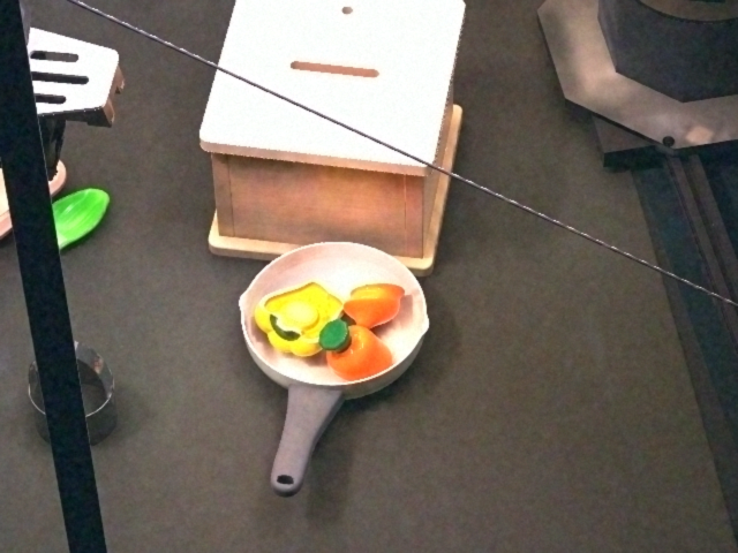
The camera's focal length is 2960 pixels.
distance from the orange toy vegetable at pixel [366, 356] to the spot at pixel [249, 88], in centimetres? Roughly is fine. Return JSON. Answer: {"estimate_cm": 19}
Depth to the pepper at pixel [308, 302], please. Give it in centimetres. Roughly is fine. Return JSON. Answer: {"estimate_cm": 189}
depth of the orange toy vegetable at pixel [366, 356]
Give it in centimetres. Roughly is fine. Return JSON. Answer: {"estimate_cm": 186}
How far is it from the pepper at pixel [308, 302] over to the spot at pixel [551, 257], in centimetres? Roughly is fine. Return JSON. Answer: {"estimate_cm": 17}
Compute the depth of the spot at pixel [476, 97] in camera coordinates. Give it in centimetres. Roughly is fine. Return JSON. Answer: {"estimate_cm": 203}
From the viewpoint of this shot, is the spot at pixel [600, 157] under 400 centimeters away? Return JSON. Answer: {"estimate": true}
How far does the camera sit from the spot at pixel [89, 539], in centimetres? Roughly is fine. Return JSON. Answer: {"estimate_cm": 159}
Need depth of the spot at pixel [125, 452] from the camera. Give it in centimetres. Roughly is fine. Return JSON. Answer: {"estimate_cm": 185}
